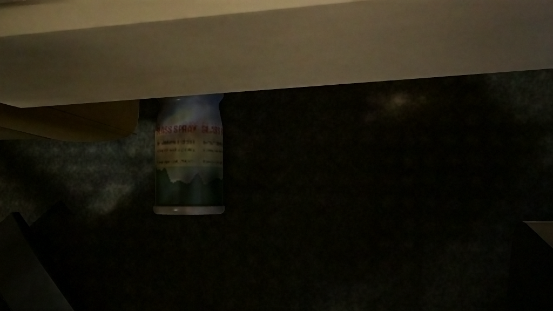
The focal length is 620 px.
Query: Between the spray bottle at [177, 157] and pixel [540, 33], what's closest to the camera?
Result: Pixel [540, 33]
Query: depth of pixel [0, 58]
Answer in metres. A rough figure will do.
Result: 0.20 m
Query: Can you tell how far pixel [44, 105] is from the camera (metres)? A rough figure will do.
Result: 0.28 m
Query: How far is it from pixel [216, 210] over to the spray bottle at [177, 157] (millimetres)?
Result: 77 mm
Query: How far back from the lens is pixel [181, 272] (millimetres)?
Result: 799 mm
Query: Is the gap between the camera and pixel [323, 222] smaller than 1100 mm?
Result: Yep
